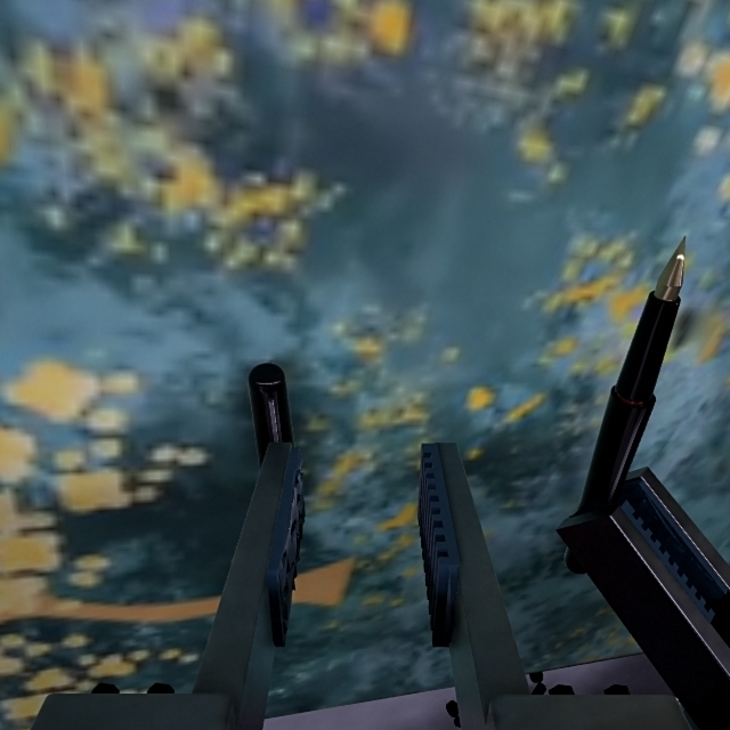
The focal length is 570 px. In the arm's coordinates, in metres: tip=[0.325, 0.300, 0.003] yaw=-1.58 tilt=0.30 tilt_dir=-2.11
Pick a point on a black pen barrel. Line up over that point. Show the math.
Black pen barrel: pixel (605, 481)
Where the gripper would land: (337, 407)
Error right in the image ≈ 0.073 m
Error up in the image ≈ -0.015 m
Image right, in the arm's axes = (cos(yaw), sin(yaw)) = (cos(-1.58), sin(-1.58)) = (-0.009, -1.000)
Image up, in the arm's axes = (-sin(yaw), cos(yaw)) = (1.000, -0.009)
Move = error right × image right + error up × image up = 0.073 × (-0.009, -1.000) + (-0.015) × (1.000, -0.009) = (-0.016, -0.073) m
Target = tip + move = (0.325, 0.300) + (-0.016, -0.073) = (0.309, 0.227) m
Distance to move = √((-0.016)² + (-0.073)²) = 0.075 m
Lined up to begin with (within 0.02 m)? 0.075 ≥ 0.02, so no
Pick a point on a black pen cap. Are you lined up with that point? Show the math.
Black pen cap: pixel (261, 396)
Where the gripper would land: (337, 407)
Error right in the image ≈ -0.022 m
Error up in the image ≈ 0.018 m
Image right, in the arm's axes = (cos(yaw), sin(yaw)) = (cos(-1.58), sin(-1.58)) = (-0.009, -1.000)
Image up, in the arm's axes = (-sin(yaw), cos(yaw)) = (1.000, -0.009)
Move = error right × image right + error up × image up = -0.022 × (-0.009, -1.000) + 0.018 × (1.000, -0.009) = (0.018, 0.022) m
Target = tip + move = (0.325, 0.300) + (0.018, 0.022) = (0.343, 0.322) m
Distance to move = √(0.018² + 0.022²) = 0.028 m
Lined up (within 0.02 m)? 0.028 ≥ 0.02, so no
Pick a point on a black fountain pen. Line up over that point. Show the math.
Black fountain pen: pixel (656, 313)
Where the gripper would land: (337, 407)
Error right in the image ≈ 0.073 m
Error up in the image ≈ 0.042 m
Image right, in the arm's axes = (cos(yaw), sin(yaw)) = (cos(-1.58), sin(-1.58)) = (-0.009, -1.000)
Image up, in the arm's axes = (-sin(yaw), cos(yaw)) = (1.000, -0.009)
Move = error right × image right + error up × image up = 0.073 × (-0.009, -1.000) + 0.042 × (1.000, -0.009) = (0.041, -0.073) m
Target = tip + move = (0.325, 0.300) + (0.041, -0.073) = (0.366, 0.227) m
Distance to move = √(0.041² + (-0.073)²) = 0.084 m
Lined up to begin with (within 0.02 m)? 0.084 ≥ 0.02, so no
